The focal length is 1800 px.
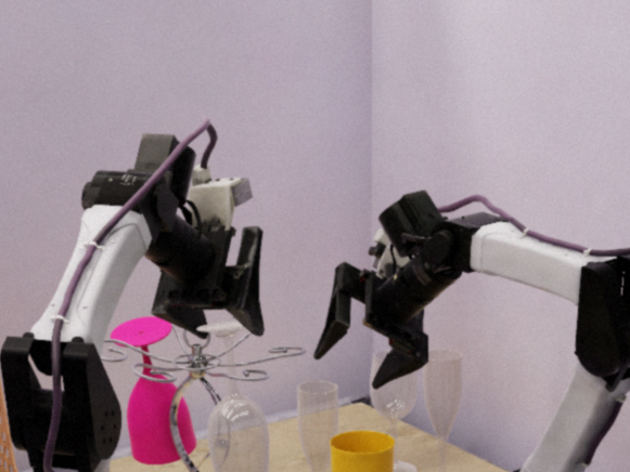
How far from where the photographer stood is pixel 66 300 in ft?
5.661

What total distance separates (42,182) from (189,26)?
1.061 ft

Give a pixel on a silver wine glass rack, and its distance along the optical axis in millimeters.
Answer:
[193, 359], 2120 millimeters

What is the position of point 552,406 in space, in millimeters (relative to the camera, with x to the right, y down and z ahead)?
(347, 249, 2632)

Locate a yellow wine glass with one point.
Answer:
[361, 457]

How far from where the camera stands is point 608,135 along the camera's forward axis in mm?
2487

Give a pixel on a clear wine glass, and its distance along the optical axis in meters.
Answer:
(247, 433), 2.013 meters

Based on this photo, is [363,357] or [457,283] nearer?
[457,283]

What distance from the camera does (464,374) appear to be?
2.792 m

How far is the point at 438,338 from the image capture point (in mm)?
2835

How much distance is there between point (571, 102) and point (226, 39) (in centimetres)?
54.0

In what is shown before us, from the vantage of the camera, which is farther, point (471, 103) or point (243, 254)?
point (471, 103)

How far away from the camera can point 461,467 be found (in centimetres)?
267.2

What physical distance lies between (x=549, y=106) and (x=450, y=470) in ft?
1.821

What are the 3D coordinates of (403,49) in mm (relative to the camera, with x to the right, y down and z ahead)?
(138, -291, 2807)

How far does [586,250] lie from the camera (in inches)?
81.31

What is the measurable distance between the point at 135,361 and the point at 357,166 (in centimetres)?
48.5

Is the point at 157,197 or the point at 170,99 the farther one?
the point at 170,99

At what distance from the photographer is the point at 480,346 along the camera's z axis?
9.026 feet

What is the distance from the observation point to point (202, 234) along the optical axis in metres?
1.998
